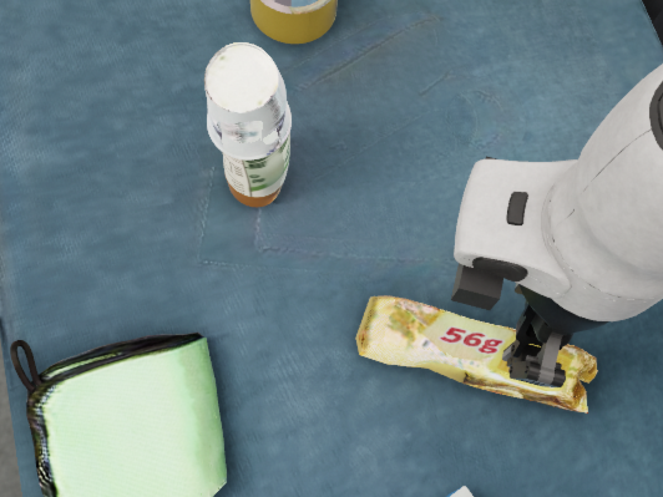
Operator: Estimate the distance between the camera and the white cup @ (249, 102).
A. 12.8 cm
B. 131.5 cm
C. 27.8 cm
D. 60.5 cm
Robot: D.
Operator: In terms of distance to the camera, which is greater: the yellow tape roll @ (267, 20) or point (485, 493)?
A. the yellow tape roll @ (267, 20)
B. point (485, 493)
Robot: A.
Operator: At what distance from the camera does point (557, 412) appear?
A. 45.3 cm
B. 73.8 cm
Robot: B.
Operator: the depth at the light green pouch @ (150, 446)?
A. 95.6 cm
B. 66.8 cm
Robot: B.
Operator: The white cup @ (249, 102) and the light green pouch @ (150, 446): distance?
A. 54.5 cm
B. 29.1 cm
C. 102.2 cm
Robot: B.
